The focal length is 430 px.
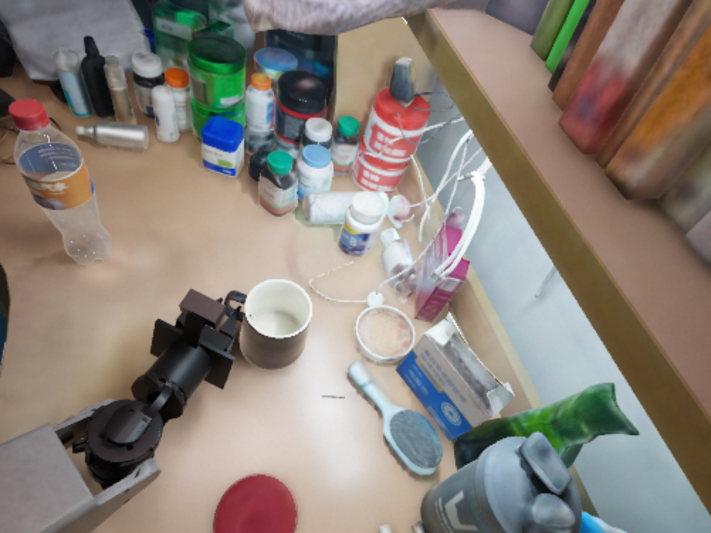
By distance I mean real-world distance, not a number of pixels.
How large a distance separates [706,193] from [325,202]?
60.0 centimetres

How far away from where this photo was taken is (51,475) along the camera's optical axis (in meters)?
0.35

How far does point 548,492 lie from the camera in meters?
0.38

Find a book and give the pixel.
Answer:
(603, 91)

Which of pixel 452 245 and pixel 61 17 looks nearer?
pixel 452 245

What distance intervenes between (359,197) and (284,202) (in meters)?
0.14

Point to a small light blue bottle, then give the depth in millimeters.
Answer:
[74,85], 750 millimeters

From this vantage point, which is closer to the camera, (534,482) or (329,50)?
(534,482)

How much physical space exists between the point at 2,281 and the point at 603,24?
1312 millimetres

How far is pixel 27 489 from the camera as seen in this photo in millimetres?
340

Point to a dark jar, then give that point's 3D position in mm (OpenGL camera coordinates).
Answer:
(297, 99), at (-105, 299, -761)

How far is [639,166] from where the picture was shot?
0.19 metres

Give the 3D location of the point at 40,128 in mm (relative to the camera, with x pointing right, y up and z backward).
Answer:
(-338, 149, -455)

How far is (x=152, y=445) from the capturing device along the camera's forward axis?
1.310 ft

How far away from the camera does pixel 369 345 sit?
25.62 inches

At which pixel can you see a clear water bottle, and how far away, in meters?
(68,203), 0.523 meters

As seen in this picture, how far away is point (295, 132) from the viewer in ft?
2.67

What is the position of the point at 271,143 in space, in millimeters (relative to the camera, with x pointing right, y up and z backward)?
(-167, 244, -845)

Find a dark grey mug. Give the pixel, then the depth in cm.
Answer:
(267,311), 64.7 cm

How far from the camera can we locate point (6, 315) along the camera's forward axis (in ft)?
3.53

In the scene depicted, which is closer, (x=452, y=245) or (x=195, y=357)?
(x=195, y=357)

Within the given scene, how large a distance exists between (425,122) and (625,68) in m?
0.57
